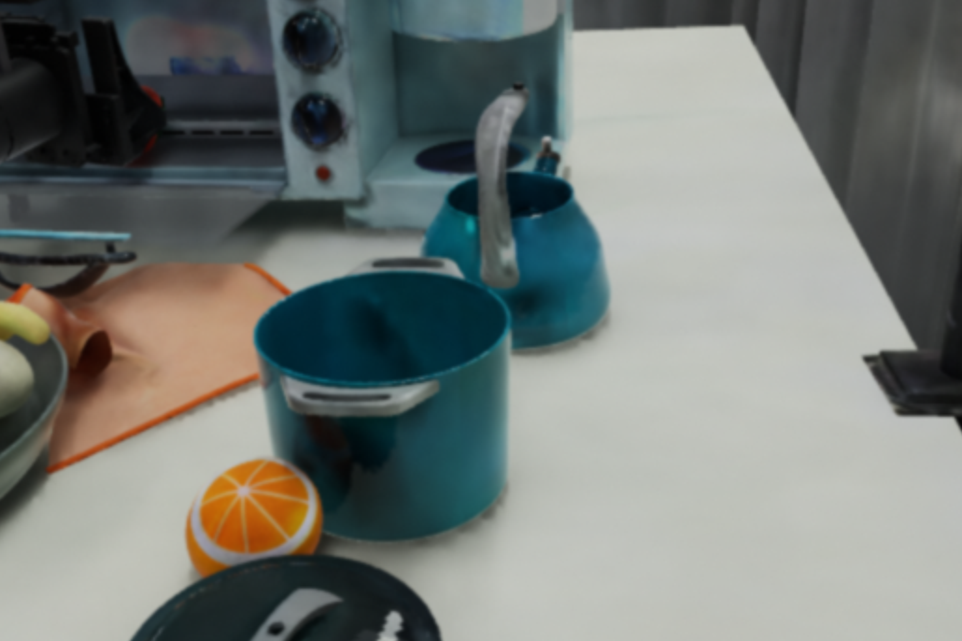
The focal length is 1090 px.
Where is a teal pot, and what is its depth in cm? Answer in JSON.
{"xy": [381, 462], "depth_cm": 45.0}
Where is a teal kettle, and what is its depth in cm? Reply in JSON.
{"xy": [544, 236], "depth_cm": 61.1}
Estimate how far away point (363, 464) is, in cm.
45.2
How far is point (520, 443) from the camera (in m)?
0.54
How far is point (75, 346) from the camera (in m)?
0.59
